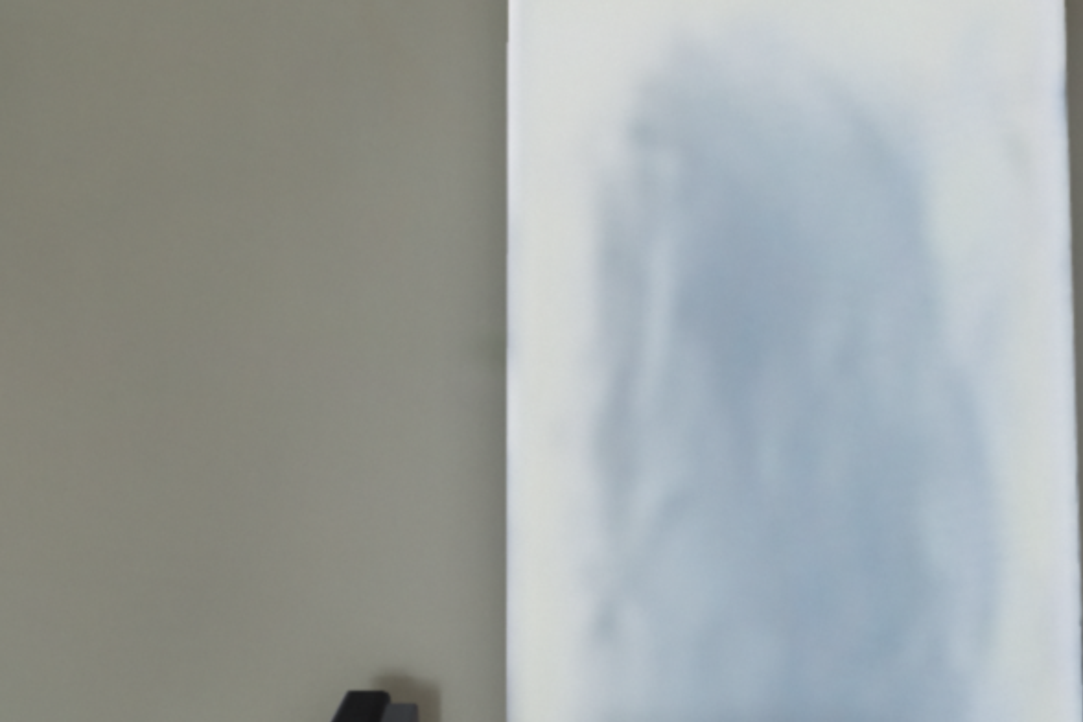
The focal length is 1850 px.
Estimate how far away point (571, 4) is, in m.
0.20
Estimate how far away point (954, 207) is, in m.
0.19
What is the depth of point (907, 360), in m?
0.19
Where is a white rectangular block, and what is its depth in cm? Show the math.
Pixel: (715, 161)
Opposite edges: (506, 416), (1077, 416)
Span in the image = 1077 − 506 = 571 px
Real span ≈ 5.9 cm
Distance = focal length × real span ÷ span in the image = 1850 × 5.9 ÷ 571 = 19.1 cm
